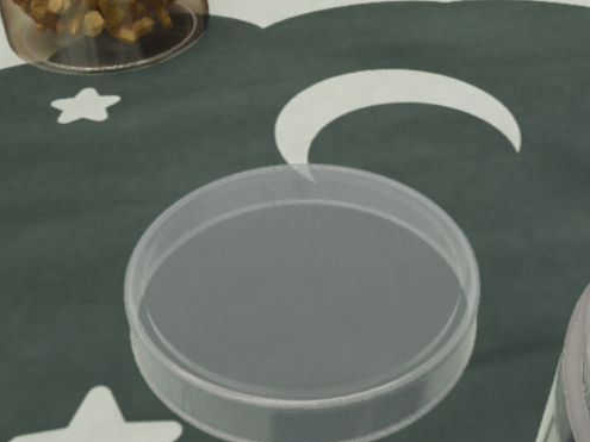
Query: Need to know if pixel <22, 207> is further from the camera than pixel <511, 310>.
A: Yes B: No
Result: A
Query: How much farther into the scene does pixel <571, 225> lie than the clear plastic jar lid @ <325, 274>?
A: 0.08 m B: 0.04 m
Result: B
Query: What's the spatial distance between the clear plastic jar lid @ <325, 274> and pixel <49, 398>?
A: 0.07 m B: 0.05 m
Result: A
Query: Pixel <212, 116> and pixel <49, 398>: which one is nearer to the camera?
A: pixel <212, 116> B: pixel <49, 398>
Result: B
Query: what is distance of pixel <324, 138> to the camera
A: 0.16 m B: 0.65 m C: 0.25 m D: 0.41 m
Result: C
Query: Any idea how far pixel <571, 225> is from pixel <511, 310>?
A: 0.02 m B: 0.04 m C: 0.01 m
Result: B
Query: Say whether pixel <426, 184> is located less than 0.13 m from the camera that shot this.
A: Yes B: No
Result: B
